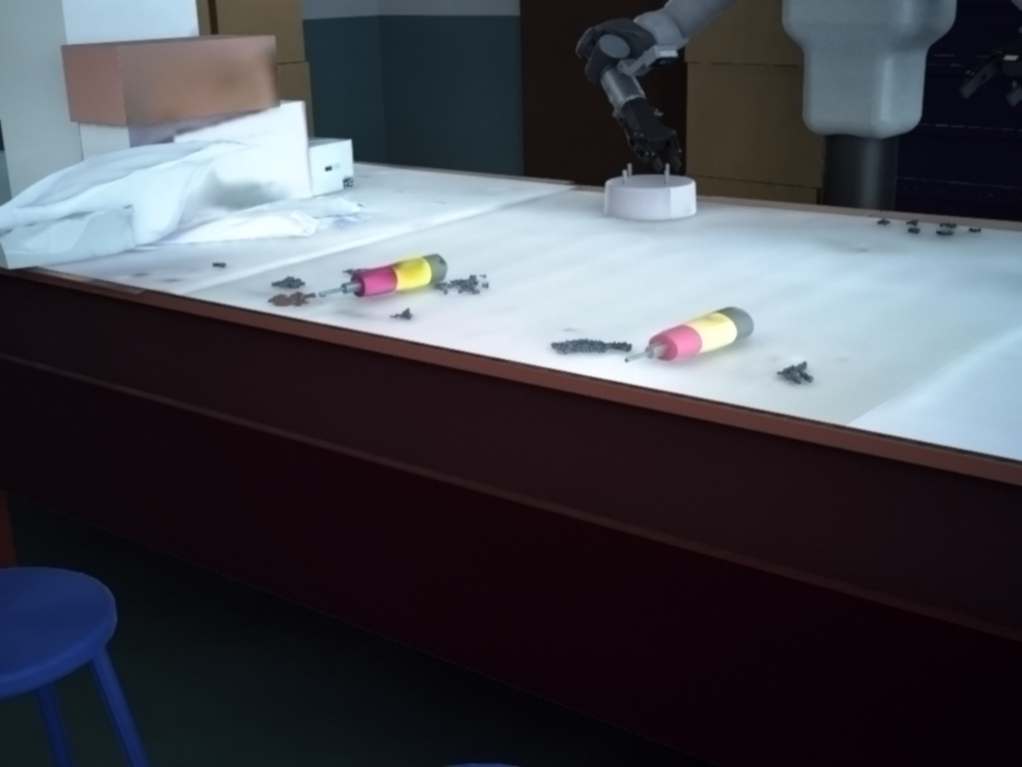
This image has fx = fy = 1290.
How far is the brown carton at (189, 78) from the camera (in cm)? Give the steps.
True size ~ 36.3 cm
Edge pixels: (66, 87), (278, 73)
Size in pixels = sqrt((278 - 66)**2 + (87 - 73)**2) = 212 px
Depth = focal length * true size / size in pixels = 1290 * 36.3 / 212 = 220.9 cm
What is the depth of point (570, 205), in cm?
229.6
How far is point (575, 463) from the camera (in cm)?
140.8
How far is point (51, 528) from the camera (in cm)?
294.5
